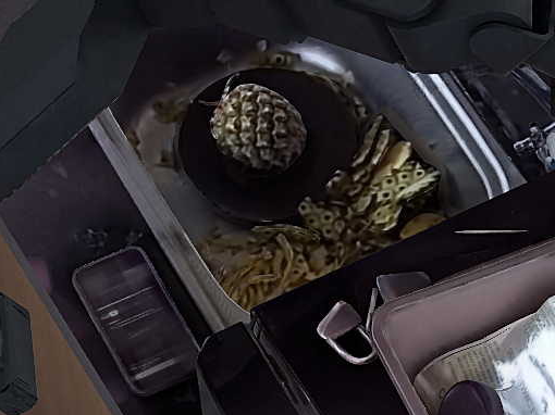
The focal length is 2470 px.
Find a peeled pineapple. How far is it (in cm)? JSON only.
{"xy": [278, 127], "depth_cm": 271.0}
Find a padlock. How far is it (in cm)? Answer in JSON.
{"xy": [335, 318], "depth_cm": 212.2}
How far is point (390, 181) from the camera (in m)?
2.692
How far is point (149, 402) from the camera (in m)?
2.452
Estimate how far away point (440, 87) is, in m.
2.642
